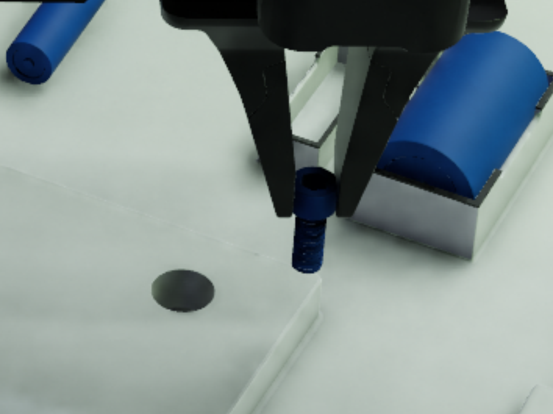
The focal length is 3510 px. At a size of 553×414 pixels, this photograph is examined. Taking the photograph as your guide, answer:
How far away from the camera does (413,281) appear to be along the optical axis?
3.159 feet

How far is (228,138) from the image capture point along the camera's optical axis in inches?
39.58

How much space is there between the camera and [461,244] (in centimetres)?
96.8

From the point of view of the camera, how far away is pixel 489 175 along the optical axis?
968 millimetres

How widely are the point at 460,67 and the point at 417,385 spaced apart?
0.334 feet

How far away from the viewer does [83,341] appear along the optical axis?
0.917m

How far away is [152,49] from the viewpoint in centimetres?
103.4

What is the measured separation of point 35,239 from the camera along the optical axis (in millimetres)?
946

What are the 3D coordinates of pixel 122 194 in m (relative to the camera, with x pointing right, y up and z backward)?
(-0.043, 0.004, -0.984)

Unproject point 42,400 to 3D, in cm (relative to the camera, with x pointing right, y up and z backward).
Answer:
(-6.0, -5.0, -89.9)

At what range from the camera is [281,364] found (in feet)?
3.052

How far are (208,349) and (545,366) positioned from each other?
0.305 feet
